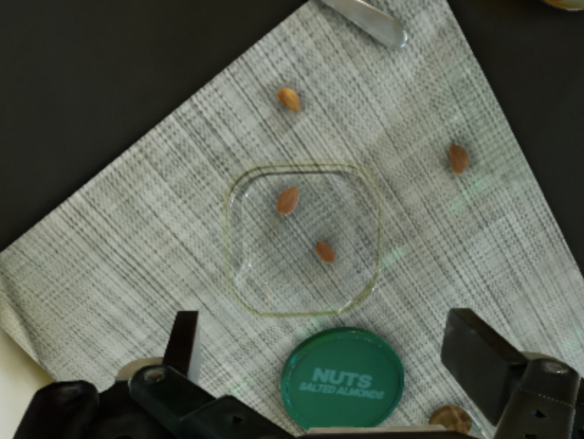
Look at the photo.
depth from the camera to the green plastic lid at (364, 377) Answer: 12.3 inches
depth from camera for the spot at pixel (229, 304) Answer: 11.7 inches
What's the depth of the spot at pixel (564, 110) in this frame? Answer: 11.6 inches
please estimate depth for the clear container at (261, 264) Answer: 11.4 inches
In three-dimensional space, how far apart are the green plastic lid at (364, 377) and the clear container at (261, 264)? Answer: 4.3 inches
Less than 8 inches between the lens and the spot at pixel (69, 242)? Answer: no
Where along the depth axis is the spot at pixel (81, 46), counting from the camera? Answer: 10.1 inches
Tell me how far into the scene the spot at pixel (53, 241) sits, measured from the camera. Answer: 10.5 inches
